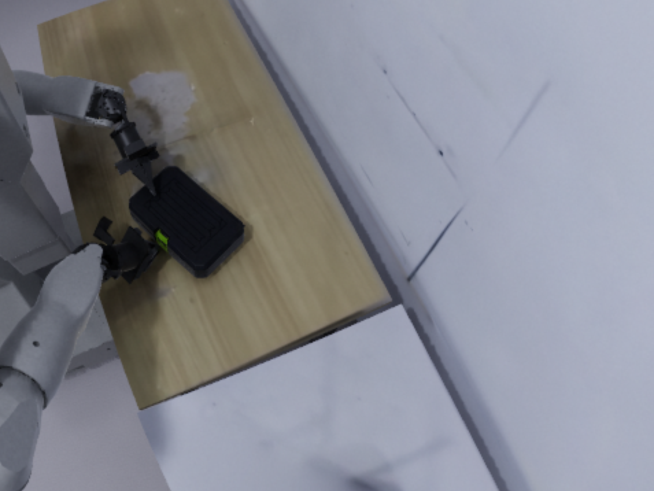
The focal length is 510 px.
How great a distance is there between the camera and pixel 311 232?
1.165 meters

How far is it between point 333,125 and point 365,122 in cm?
19.9

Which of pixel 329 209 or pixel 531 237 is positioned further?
pixel 329 209

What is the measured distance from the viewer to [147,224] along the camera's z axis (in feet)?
3.430

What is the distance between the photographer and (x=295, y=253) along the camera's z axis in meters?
1.138

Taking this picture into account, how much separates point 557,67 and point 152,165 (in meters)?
0.957

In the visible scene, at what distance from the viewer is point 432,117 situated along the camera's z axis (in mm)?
789

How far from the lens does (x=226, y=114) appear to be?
4.145 ft

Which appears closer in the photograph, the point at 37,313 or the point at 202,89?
the point at 37,313

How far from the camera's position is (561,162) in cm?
55.5

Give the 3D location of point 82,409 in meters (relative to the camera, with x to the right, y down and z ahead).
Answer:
(-0.862, 0.577, 1.586)

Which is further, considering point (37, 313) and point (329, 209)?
point (329, 209)

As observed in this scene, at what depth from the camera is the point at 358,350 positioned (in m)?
1.065

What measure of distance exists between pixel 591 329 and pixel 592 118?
296mm

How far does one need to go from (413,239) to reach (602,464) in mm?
596

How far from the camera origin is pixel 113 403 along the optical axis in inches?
63.58

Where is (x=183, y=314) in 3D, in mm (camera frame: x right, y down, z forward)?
(-306, 147, 1041)
